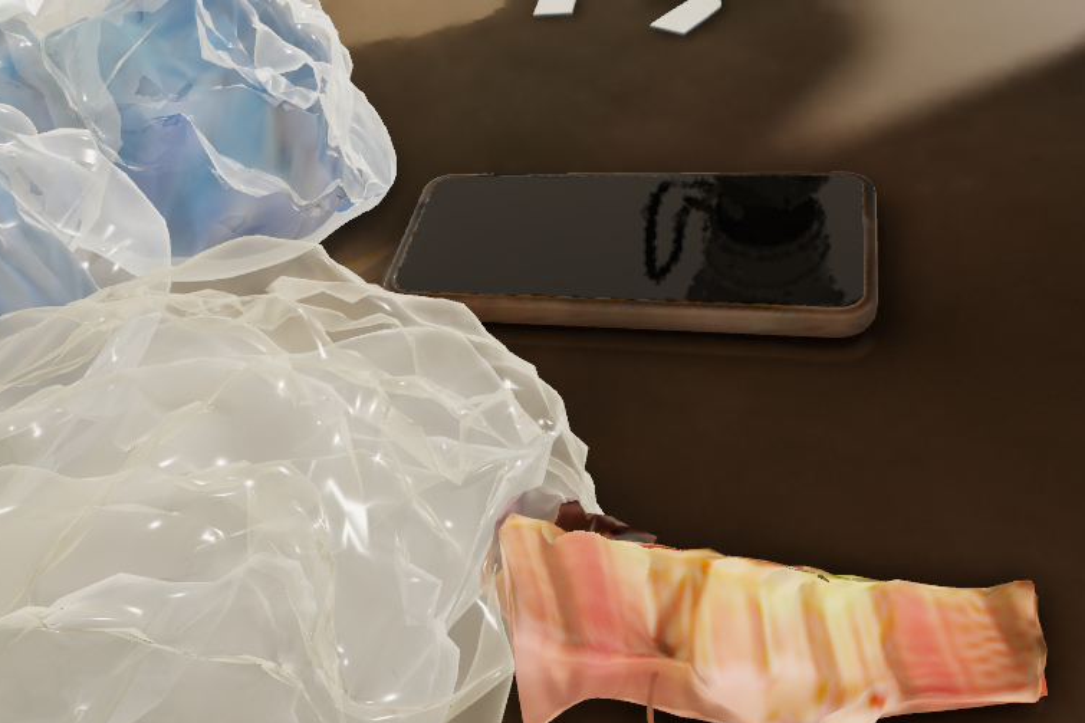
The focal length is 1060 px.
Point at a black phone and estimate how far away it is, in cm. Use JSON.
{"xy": [814, 262], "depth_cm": 34.7}
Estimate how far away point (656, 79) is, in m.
0.469
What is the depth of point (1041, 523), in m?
0.275
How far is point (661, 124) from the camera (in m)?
0.442
